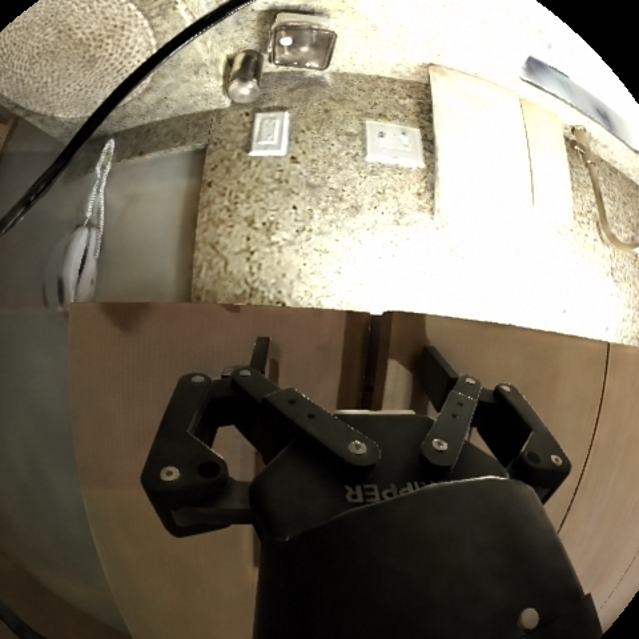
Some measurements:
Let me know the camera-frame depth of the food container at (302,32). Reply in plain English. The range from the camera to the food container at (302,32) is 35.5 cm.
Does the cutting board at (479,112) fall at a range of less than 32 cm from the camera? nope
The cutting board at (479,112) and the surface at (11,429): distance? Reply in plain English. distance from the cutting board at (479,112) to the surface at (11,429) is roughly 153.6 cm
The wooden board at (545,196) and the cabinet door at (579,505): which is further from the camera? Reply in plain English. When the wooden board at (545,196) and the cabinet door at (579,505) are compared by camera distance, the farther is the wooden board.
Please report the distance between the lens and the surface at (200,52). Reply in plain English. From the viewpoint of this photo, the surface at (200,52) is 34.3 cm away.
